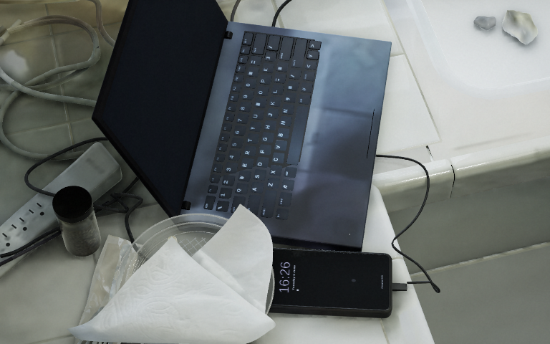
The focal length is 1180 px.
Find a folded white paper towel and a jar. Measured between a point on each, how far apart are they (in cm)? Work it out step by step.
Folded white paper towel: pixel (223, 304), depth: about 134.1 cm
Jar: pixel (81, 242), depth: about 139.1 cm
Offset in the image plane: about 18.2 cm
Depth offset = 139.1 - 134.1 = 5.0 cm
Total distance = sqrt(offset in the image plane^2 + depth offset^2) = sqrt(18.2^2 + 5.0^2) = 18.9 cm
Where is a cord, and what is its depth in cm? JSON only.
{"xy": [72, 100], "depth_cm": 153.3}
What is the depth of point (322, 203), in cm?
143.9
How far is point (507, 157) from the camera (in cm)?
150.1
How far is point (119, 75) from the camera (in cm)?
131.9
